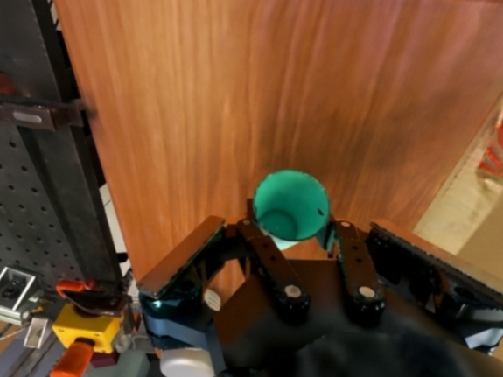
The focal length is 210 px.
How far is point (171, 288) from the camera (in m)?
0.079
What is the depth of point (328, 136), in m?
0.190
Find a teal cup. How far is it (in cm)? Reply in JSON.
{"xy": [277, 197], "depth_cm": 17.9}
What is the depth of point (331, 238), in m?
0.130
